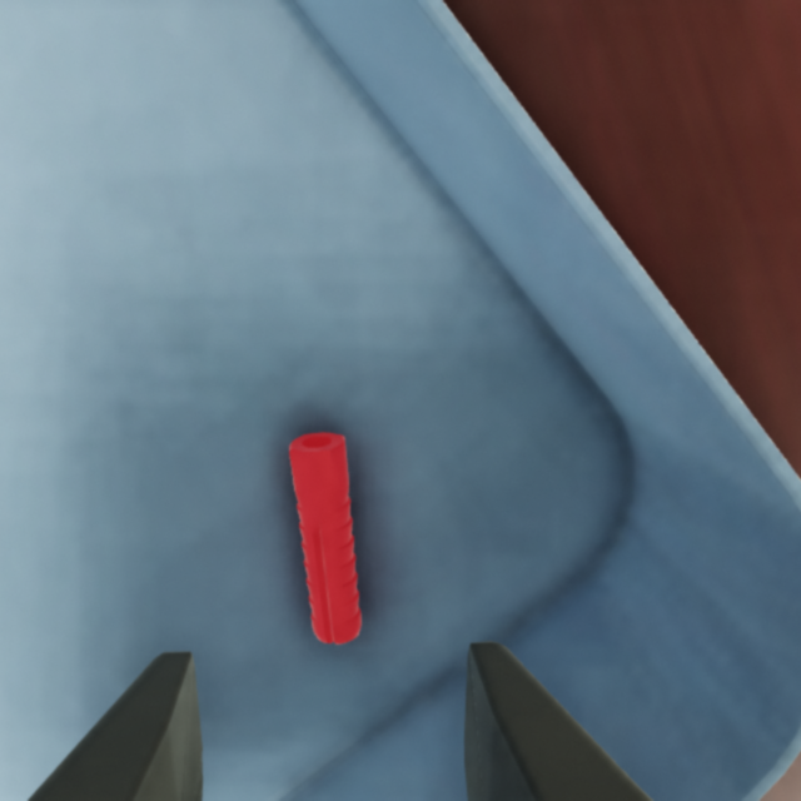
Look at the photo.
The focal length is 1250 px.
1. What's the real length of the red wall anchor seen at (313, 474), longest dimension?
Around 25 mm.
2. I'd like the distance from the camera to the red wall anchor seen at (313, 474).
Around 139 mm.
